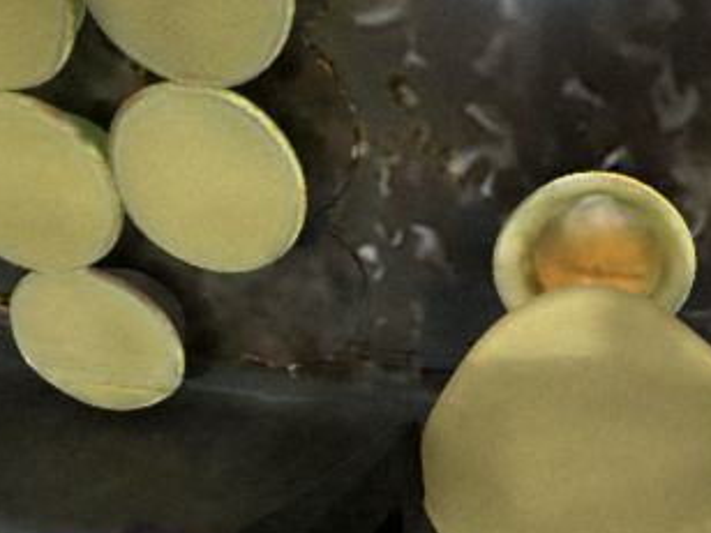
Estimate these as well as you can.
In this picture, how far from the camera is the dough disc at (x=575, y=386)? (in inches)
3.8 in
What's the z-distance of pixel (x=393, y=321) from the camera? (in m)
0.202 m
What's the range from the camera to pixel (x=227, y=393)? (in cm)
23.5 cm
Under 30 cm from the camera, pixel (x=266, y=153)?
Yes
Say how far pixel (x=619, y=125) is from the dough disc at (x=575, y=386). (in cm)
8.6 cm
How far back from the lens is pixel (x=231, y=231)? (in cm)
18.1 cm
